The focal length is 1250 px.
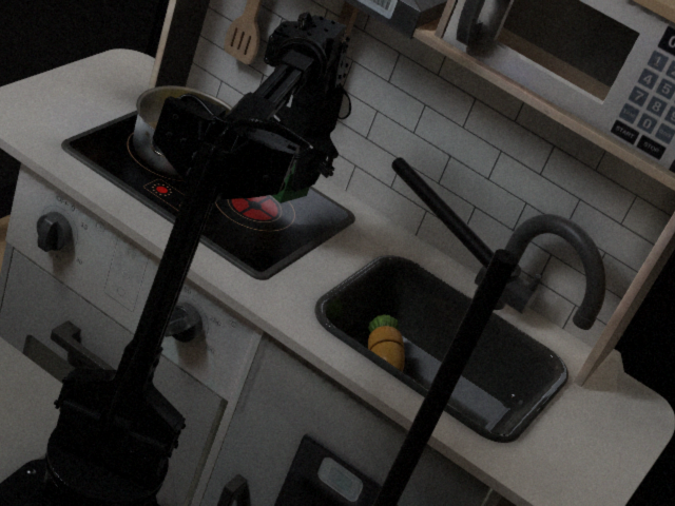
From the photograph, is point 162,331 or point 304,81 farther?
point 304,81

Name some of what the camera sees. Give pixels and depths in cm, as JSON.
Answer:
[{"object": "tap lever", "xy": [521, 307], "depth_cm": 132.5}, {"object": "wooden slotted spatula", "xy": [245, 28], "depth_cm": 141.3}, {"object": "tap spout", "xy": [595, 264], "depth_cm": 123.7}]

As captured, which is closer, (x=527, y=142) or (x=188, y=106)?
(x=188, y=106)

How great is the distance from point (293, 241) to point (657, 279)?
0.989 m

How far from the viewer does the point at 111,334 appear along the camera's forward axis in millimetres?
1351

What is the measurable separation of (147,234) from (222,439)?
23.2 centimetres

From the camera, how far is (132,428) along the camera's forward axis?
1.005m

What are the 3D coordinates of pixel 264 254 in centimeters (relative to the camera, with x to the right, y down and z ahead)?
(-7.6, 0.2, 129.1)

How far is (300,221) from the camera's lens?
1360mm

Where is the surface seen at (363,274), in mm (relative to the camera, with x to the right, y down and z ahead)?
(27, 23, 1315)

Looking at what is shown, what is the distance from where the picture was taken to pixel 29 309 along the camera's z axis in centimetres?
140.8

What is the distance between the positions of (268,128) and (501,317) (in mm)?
505

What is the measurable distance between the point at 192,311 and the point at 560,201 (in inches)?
15.65

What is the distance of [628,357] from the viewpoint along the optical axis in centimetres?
217.4

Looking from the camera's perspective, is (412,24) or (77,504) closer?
(77,504)

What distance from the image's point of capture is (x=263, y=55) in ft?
4.728

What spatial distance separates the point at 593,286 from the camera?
1240 millimetres

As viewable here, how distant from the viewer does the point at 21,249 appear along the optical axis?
137.8 cm
